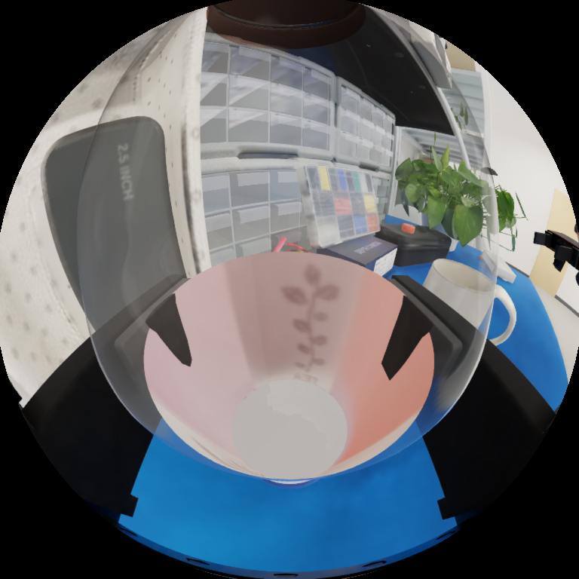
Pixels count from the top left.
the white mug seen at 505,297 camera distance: 11 centimeters
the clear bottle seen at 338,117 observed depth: 4 centimeters
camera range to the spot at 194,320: 6 centimeters
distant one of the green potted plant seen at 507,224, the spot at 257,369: the green potted plant seen at 507,224
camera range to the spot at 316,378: 11 centimeters
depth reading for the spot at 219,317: 7 centimeters
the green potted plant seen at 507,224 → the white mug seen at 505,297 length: 58 centimeters
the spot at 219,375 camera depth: 8 centimeters
